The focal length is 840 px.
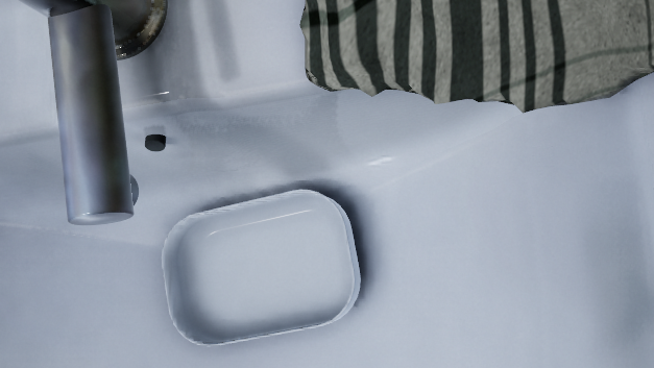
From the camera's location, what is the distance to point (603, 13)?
369mm

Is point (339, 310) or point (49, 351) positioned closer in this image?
point (339, 310)

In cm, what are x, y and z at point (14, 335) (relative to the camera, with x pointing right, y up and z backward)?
(-19.9, -9.6, -53.4)

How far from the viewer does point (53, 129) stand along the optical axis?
438mm

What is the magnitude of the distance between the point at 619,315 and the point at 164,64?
0.25 metres

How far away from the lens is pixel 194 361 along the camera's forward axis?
0.52m

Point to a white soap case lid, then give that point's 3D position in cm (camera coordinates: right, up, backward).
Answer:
(218, 251), at (-6.8, -4.3, -52.9)

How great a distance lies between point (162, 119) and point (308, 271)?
5.48 inches

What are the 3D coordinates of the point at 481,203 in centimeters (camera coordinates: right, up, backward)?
(8.6, -1.1, -46.8)

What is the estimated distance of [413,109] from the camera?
44.2cm

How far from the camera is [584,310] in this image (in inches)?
16.24

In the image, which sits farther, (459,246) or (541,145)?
(459,246)

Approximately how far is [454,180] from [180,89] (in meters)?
0.17

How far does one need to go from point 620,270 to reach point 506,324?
0.270 ft

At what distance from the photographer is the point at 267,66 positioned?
411 mm

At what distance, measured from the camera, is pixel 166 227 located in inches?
21.15

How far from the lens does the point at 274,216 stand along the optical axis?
20.44 inches
